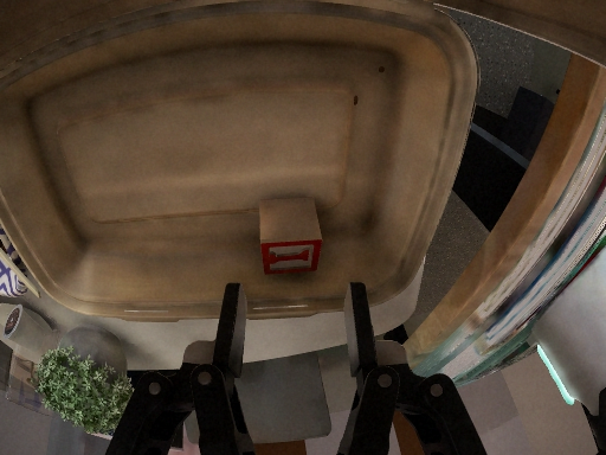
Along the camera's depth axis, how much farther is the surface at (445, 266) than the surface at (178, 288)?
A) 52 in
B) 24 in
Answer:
A) 52 in
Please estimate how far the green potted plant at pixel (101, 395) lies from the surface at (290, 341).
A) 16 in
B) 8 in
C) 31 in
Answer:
B) 8 in
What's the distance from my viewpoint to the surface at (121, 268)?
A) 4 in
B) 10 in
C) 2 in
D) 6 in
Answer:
D) 6 in
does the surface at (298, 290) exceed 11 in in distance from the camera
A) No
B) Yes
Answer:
A) No
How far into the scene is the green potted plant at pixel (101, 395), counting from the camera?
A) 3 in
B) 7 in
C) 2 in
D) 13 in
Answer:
B) 7 in
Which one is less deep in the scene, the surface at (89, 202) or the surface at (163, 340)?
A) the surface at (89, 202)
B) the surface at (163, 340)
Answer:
A) the surface at (89, 202)
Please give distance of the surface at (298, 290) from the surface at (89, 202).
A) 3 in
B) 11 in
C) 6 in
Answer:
C) 6 in
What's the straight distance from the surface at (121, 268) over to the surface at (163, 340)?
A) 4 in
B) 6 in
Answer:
B) 6 in
